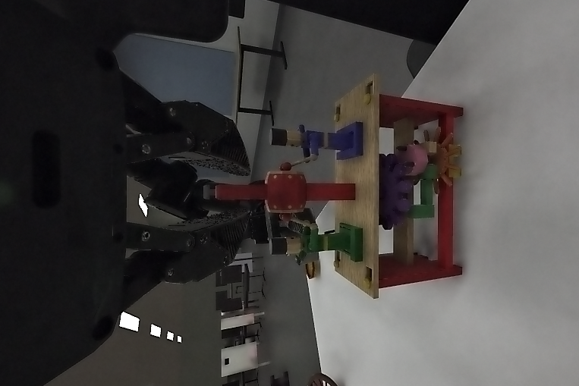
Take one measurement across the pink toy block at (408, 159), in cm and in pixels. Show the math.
Physical size ≈ 2.9 cm
Edge pixels: (396, 160), (427, 158)
Size in pixels = √((427 − 396)² + (160 − 158)²) = 31 px
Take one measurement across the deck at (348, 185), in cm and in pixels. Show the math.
Physical size ≈ 6.3 cm
Edge pixels: (305, 185), (378, 185)
Size in pixels = 378 − 305 = 73 px
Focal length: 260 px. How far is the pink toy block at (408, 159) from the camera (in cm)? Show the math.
Depth = focal length × physical size ÷ size in pixels = 260 × 2.9 ÷ 31 = 24.3 cm
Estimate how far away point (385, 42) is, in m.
1.694
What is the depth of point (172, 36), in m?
0.392
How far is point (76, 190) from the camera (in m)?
0.060
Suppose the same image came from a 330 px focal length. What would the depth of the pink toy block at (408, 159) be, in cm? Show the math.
Depth = focal length × physical size ÷ size in pixels = 330 × 2.9 ÷ 31 = 30.9 cm
